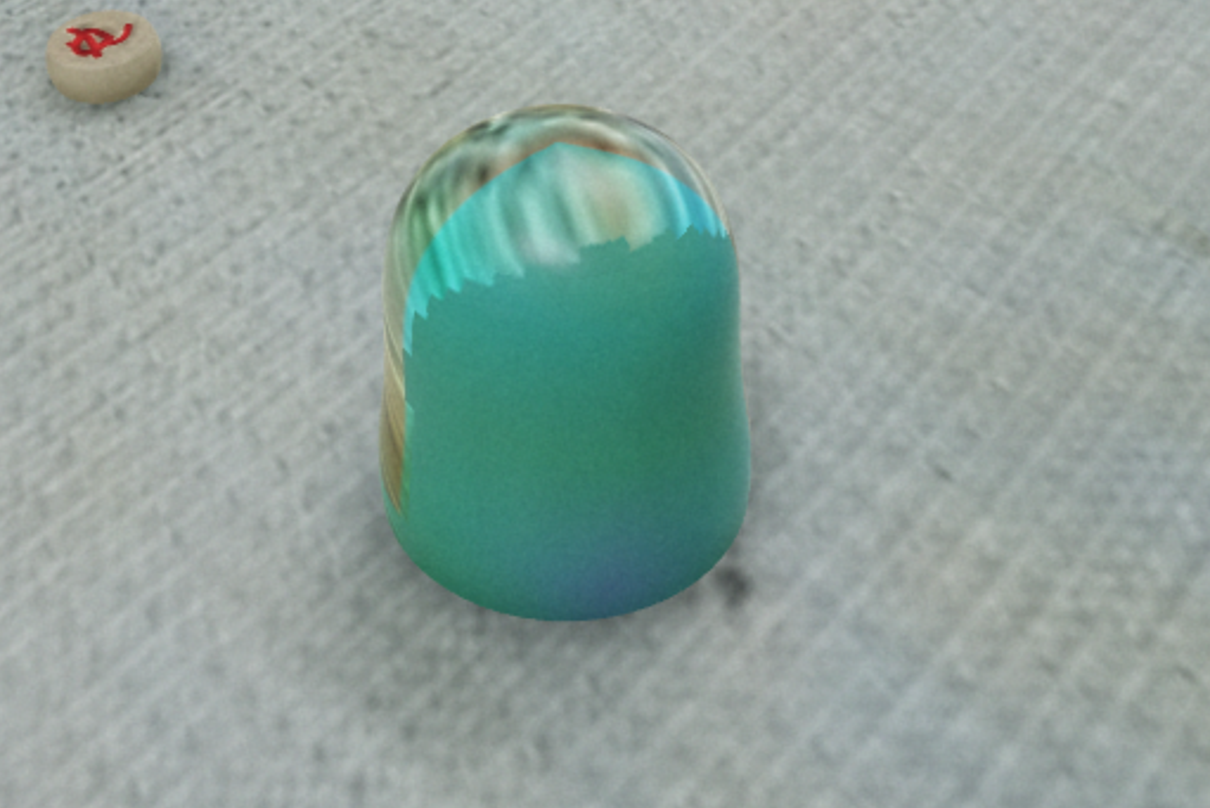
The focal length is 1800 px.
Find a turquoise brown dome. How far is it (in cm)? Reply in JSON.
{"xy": [496, 283], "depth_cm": 24.7}
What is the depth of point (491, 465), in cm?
26.1
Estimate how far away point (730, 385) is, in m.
0.268
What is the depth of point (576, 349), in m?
0.247
